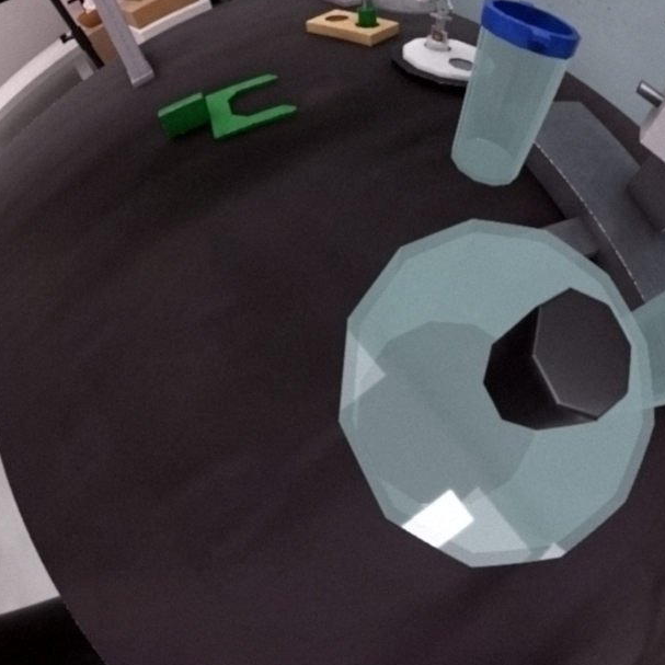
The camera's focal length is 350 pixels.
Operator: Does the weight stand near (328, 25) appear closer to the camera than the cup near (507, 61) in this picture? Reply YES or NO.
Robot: NO.
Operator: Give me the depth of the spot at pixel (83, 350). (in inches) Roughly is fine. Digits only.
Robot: 7
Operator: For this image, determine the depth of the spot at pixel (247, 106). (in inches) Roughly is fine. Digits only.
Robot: 9
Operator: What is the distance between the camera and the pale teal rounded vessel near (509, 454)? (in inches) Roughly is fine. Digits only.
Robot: 3
